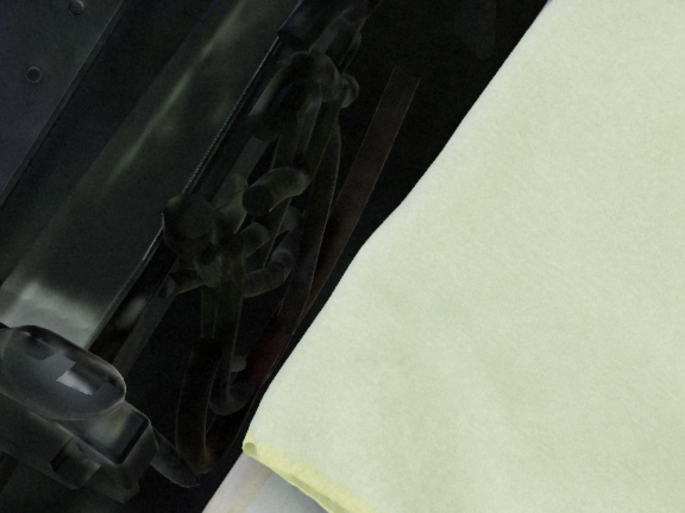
Q: i need the depth for the surface at 305,95
(in centimetres)
A: 104.6
Q: Let me know the depth of the surface at 322,16. (in centimetres)
A: 106.7
Q: distance from camera to the surface at 263,400? (in centimetres)
A: 101.9
Q: From the camera's point of view, how much farther is the surface at 463,81 than the surface at 668,263? (in centimetres)
A: 83.8
Q: For the surface at 459,49 and the surface at 226,133, whose distance to the camera is larger?
A: surface at 459,49
Q: how far the surface at 668,263 from the surface at 463,81
(in centimetres)
A: 84.4
